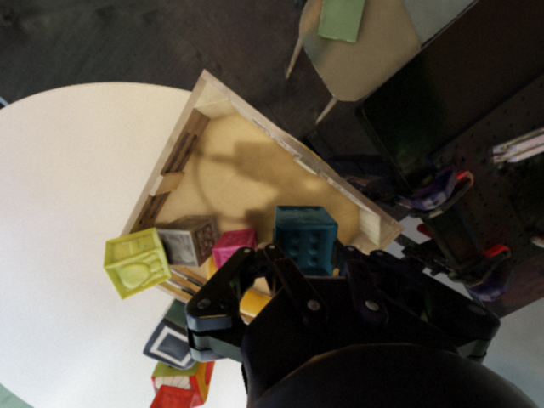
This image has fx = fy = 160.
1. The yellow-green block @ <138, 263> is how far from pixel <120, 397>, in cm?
49.8
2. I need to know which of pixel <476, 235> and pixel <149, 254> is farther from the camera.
pixel <476, 235>
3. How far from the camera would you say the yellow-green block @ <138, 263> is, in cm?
18.5
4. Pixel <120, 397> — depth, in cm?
38.8
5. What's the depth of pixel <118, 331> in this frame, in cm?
33.1
